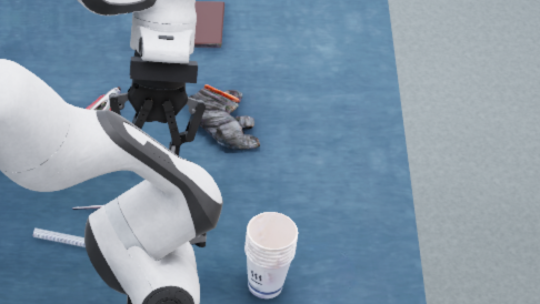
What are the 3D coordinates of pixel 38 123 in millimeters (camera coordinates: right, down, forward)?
(-263, -32, 2159)

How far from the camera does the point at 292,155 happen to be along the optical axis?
3.048 metres

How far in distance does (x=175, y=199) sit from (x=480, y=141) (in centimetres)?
190.2

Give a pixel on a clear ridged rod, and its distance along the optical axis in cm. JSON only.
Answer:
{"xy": [58, 236], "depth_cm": 286.7}

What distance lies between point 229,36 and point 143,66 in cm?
68.7

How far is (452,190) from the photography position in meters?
4.060

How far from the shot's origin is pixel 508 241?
156.29 inches

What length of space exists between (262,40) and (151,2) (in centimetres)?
69.0

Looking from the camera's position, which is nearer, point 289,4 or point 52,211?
point 52,211

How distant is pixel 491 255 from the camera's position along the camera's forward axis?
3.937m

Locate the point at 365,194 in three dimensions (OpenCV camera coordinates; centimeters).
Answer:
(15.0, 6.8, 300.2)

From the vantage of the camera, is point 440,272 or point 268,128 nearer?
point 268,128

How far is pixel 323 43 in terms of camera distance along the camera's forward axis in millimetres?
3242

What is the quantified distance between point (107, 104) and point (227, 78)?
0.223 m

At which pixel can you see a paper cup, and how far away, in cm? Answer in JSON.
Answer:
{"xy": [276, 237], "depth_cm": 281.6}

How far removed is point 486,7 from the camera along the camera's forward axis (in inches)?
176.82

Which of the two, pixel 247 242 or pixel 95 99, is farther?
pixel 95 99

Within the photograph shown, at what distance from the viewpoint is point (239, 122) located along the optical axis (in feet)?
10.074

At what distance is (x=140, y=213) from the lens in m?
2.379
